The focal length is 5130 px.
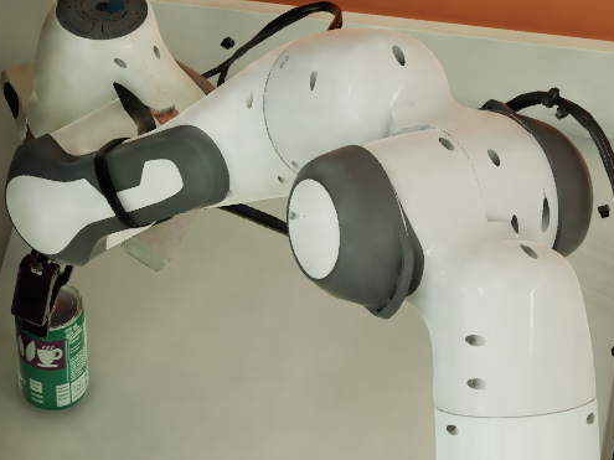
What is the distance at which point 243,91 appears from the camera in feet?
11.891

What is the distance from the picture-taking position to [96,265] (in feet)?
14.028

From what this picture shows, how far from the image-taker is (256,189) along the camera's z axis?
143.39 inches

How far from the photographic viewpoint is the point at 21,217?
3791 mm

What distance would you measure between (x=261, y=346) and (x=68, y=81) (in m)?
0.452

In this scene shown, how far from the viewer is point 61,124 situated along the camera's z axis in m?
3.879

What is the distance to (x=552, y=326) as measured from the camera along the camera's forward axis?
3416 mm

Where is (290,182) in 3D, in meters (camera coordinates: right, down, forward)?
(-0.011, -0.033, 3.626)

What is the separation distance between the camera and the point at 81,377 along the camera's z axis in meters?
4.151

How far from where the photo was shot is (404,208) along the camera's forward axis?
11.292 feet

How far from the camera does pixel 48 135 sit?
379.6 centimetres

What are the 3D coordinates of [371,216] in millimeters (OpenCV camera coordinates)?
(43, -9, 3432)

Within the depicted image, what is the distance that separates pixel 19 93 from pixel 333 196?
575 mm

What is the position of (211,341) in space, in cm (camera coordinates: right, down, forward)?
(-7.9, 9.2, 421.9)

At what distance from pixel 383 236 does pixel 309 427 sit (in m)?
0.742
